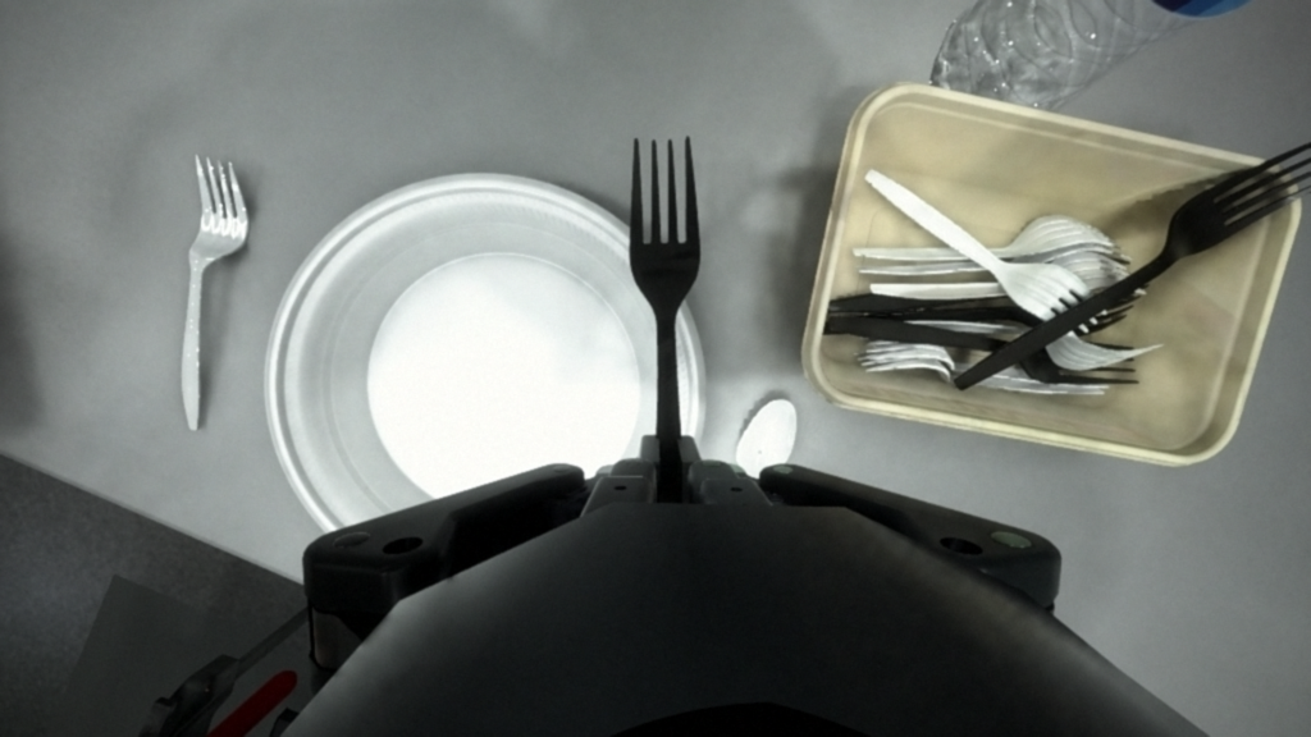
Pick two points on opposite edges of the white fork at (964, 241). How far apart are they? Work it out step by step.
Actual span ≈ 11.4 cm
Opposite edges: (879, 192), (1073, 305)
Span in pixels = √((1073 - 879)² + (305 - 192)²) = 225 px
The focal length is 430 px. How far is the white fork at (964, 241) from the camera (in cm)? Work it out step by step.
Depth = focal length × actual span / span in pixels = 430 × 11.4 / 225 = 21.8 cm
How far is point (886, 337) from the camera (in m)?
0.233
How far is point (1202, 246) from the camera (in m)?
0.215
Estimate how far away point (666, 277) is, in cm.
16.7
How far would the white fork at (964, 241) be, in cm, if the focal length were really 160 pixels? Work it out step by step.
Depth = focal length × actual span / span in pixels = 160 × 11.4 / 225 = 8.1 cm
